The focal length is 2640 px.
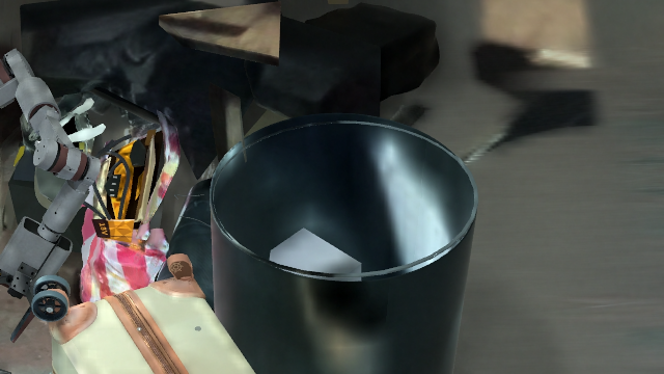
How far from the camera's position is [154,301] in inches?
146.59

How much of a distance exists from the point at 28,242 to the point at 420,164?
65.1cm

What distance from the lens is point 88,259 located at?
4423mm

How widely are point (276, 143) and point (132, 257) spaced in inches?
12.75

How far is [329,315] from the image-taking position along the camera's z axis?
3944mm

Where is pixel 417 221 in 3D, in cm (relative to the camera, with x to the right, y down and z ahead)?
(13.9, 5.6, 428.5)

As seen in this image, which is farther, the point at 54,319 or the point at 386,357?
the point at 386,357

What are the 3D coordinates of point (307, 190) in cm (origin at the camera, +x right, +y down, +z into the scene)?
(-4.0, 0.6, 429.7)

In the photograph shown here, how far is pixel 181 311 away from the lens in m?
3.711

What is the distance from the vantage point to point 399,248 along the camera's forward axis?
14.240 feet

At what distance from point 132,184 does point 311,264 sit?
0.507 metres

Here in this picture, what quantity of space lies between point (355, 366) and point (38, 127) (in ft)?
2.002

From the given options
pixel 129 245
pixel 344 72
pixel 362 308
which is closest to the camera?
pixel 362 308

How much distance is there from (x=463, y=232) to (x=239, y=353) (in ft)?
1.593

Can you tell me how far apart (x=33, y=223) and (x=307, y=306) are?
17.52 inches

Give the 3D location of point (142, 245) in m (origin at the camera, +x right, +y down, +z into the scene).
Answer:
(-0.312, 0.097, 4.347)

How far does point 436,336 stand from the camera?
4.064m

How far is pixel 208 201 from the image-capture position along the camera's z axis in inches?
176.64

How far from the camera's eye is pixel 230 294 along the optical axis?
13.257ft

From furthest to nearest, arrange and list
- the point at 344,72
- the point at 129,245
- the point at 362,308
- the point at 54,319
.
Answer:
the point at 344,72
the point at 129,245
the point at 362,308
the point at 54,319

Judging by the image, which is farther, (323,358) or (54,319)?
(323,358)

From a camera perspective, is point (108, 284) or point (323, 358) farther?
point (108, 284)

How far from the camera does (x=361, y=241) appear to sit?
4.364m
